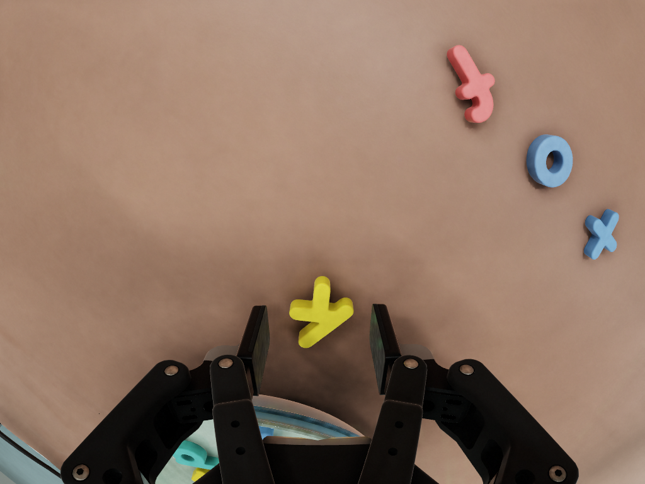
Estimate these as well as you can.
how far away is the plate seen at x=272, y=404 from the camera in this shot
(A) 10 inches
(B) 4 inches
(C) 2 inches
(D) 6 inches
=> D
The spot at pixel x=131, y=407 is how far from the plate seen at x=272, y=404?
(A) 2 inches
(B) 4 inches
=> B
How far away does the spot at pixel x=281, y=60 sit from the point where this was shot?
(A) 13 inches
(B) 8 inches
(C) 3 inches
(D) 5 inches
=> D
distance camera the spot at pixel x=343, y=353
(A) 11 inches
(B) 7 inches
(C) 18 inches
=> B
